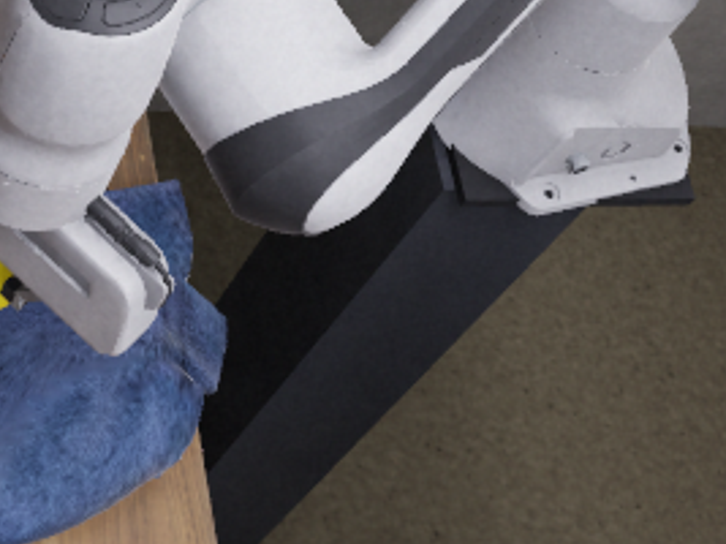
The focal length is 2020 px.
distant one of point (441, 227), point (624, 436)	point (624, 436)
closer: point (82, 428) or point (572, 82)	point (82, 428)
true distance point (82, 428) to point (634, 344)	147 cm
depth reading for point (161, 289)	104 cm
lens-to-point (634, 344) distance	263 cm
